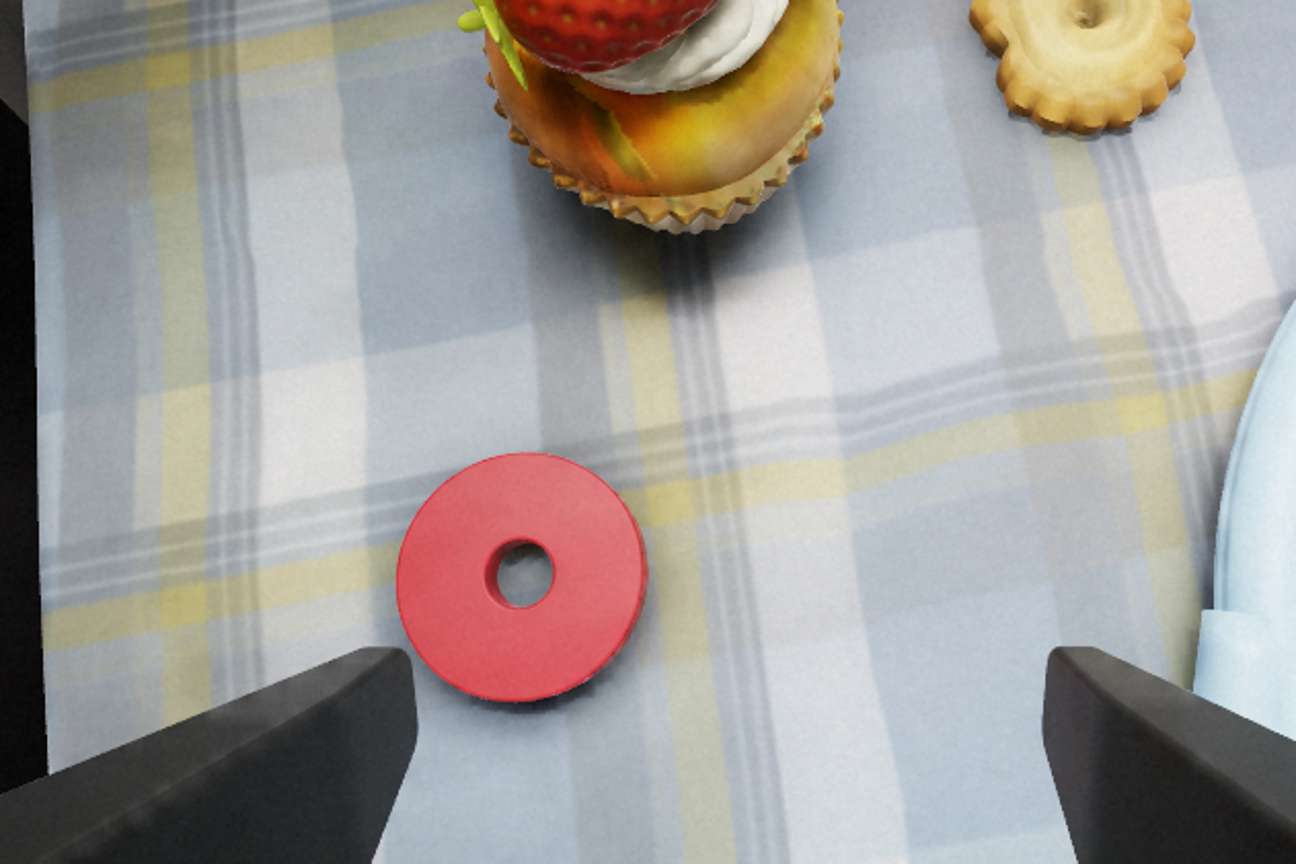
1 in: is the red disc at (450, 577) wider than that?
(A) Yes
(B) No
A
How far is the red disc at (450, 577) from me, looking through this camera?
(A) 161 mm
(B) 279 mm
A
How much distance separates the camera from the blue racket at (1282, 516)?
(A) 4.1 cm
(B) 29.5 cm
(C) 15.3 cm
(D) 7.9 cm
C
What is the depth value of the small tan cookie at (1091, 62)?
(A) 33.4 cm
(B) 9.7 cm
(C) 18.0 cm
C
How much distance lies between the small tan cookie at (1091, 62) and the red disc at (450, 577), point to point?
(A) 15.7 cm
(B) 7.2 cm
A
